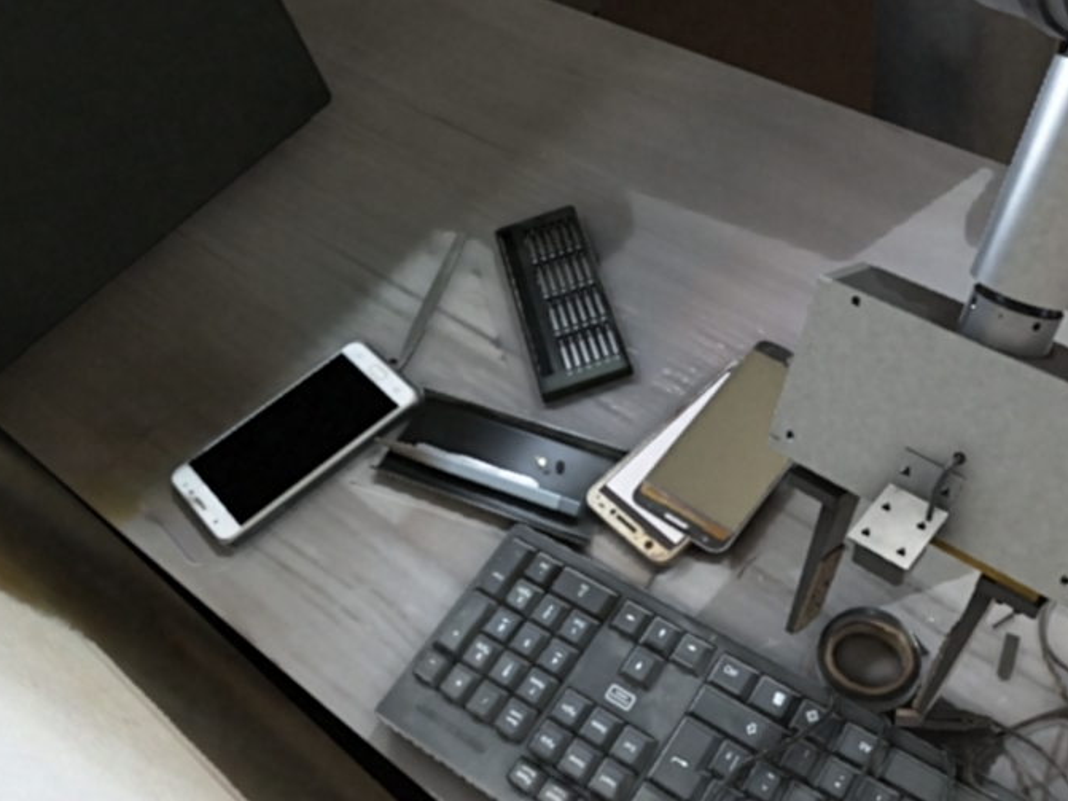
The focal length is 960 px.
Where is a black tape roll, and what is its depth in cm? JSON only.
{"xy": [903, 639], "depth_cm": 48.5}
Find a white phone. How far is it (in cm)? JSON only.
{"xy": [350, 381], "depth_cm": 63.7}
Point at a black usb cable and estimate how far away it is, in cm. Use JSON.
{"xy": [952, 717], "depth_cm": 46.2}
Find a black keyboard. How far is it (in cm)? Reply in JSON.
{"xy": [772, 782], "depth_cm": 44.9}
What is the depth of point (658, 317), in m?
0.641
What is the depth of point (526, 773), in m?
0.469
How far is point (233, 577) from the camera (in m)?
0.586
